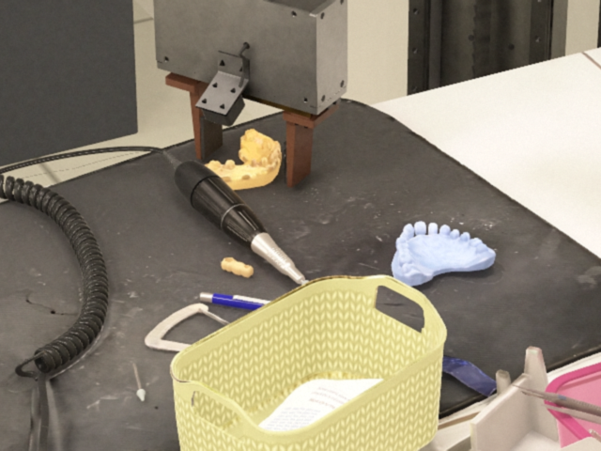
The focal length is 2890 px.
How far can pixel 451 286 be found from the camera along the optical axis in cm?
206.2

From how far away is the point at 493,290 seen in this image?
2057 mm

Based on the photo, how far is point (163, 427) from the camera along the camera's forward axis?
191.3 cm

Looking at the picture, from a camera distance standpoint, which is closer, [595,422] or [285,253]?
[595,422]

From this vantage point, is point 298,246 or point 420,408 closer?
point 420,408

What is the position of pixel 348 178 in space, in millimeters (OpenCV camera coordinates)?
(37, -36, 2195)

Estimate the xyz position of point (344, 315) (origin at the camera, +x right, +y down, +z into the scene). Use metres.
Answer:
(0.029, 0.060, 1.931)

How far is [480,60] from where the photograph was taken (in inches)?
103.42

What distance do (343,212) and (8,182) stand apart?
0.824 ft

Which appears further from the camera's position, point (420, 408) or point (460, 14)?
point (460, 14)

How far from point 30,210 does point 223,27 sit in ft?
0.655

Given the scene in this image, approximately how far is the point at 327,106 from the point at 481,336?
0.230m

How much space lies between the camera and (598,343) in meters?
1.998

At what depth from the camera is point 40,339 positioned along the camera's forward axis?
78.97 inches

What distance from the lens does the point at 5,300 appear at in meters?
2.050

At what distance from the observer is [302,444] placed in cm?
177.5

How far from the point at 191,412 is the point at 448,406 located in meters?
0.206
